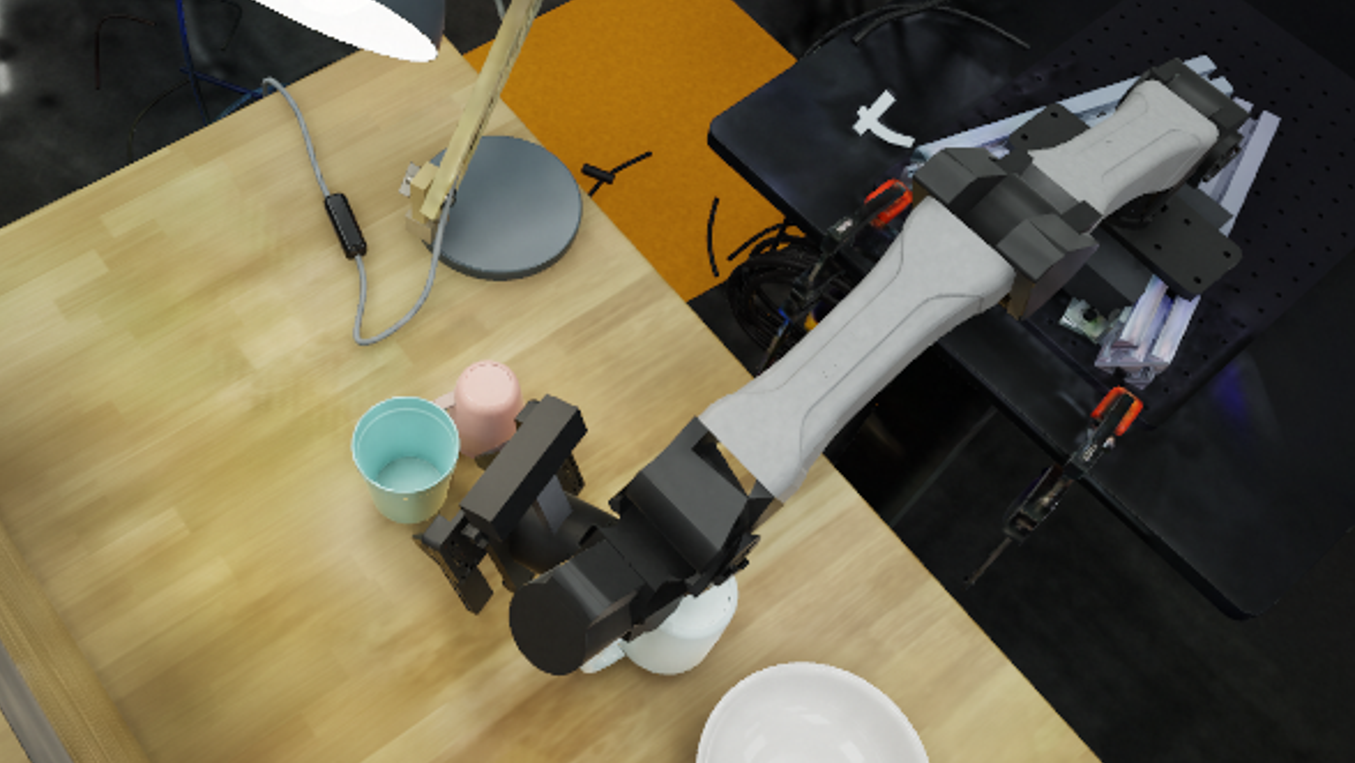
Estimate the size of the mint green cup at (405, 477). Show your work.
True size ≈ 9.3 cm
Endpoints: (405, 397), (405, 522)
Size in the image = 522 − 397 = 125 px
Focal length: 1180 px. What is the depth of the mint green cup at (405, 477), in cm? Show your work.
Distance from the camera = focal length × true size / size in the image = 1180 × 9.3 / 125 = 87.8 cm
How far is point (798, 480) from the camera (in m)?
0.684
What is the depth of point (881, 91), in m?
1.092
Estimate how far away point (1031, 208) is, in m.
0.699
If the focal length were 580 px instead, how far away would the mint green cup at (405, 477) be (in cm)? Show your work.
Distance from the camera = focal length × true size / size in the image = 580 × 9.3 / 125 = 43.2 cm
